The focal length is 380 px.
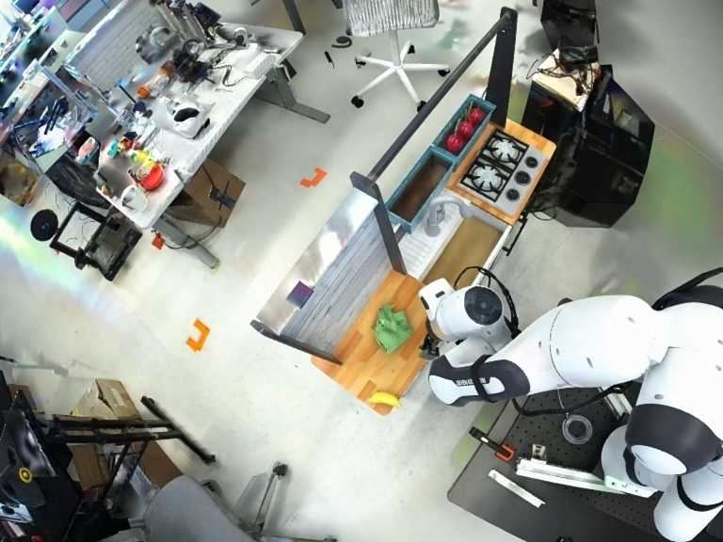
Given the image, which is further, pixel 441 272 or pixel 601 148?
pixel 601 148

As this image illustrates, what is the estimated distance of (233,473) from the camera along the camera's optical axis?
1.588m

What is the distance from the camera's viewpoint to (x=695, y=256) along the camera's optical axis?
4.863ft

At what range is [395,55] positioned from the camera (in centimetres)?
192.0

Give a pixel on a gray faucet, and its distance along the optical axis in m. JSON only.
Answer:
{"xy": [463, 211], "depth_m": 1.013}

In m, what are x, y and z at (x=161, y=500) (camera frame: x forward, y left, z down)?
(1.141, 0.787, 0.902)

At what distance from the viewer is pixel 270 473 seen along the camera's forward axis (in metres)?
1.564

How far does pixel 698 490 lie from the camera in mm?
308

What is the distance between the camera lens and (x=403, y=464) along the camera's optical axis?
58.55 inches

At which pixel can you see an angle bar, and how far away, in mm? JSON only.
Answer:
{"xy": [495, 475], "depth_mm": 781}

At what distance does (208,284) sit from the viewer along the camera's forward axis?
1.923 metres

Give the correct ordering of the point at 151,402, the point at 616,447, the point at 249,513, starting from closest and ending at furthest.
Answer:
the point at 616,447 → the point at 249,513 → the point at 151,402

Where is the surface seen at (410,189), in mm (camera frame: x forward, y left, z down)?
(1121, -151, -248)

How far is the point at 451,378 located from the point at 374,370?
535 millimetres

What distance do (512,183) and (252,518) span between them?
72.86 inches

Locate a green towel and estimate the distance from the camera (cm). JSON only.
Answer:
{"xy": [390, 333], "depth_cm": 106.4}

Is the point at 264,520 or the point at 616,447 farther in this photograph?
the point at 264,520

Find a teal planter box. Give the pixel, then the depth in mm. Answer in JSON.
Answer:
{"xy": [432, 161], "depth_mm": 1142}

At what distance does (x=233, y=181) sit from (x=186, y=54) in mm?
784

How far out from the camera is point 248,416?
65.68 inches

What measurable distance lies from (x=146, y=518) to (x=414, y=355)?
1284 millimetres
